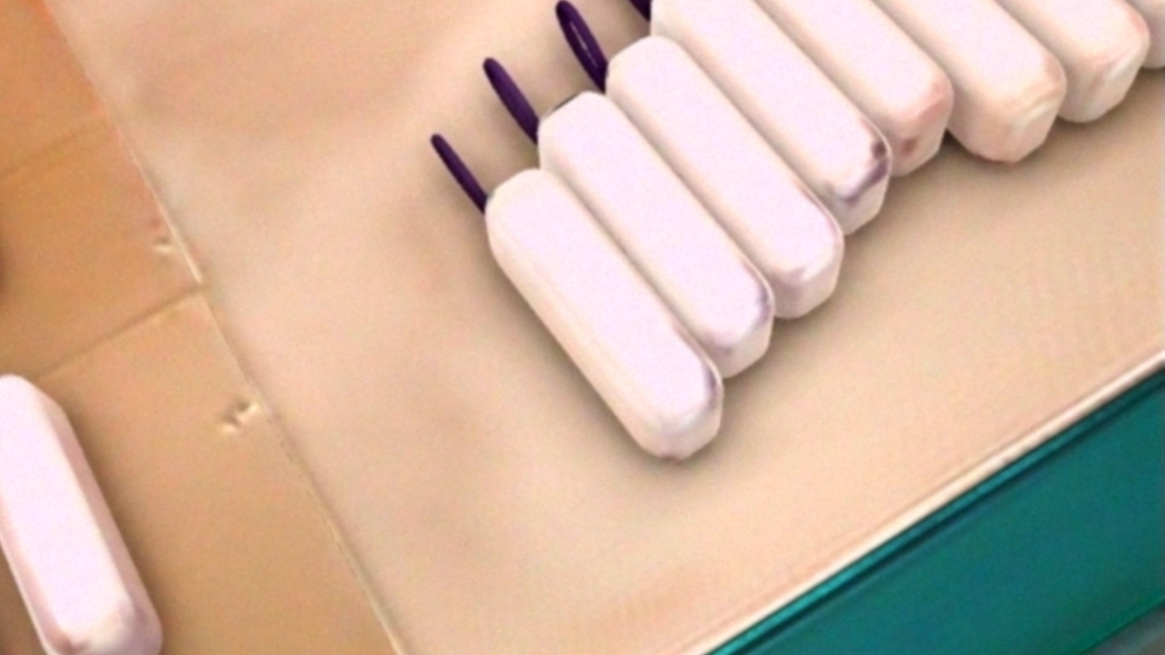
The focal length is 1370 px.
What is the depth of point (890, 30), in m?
0.459
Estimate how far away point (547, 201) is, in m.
0.451
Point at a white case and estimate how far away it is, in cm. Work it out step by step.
Pixel: (799, 243)
Edges: (632, 45), (828, 297)
Span in pixels = sqrt((828 - 632)^2 + (297 - 45)^2) = 319 px
Real span: about 10.8 cm
Distance = focal length * real span / span in pixels = 1370 * 10.8 / 319 = 46.4 cm
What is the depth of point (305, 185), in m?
0.508
